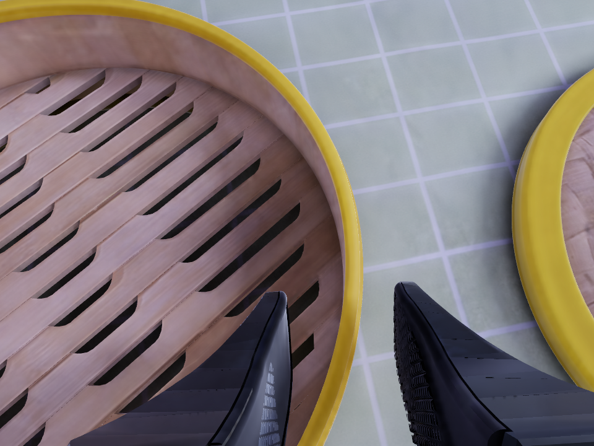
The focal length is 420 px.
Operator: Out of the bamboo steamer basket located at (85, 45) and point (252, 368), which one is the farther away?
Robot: It would be the bamboo steamer basket located at (85, 45).
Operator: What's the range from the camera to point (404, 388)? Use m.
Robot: Roughly 0.100 m from the viewpoint.
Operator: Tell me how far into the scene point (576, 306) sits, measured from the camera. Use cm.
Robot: That's 16.5 cm.
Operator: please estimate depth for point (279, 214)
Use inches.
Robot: Close to 7.0 in.
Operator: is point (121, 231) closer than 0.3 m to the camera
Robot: Yes.
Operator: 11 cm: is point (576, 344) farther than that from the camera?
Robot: Yes.
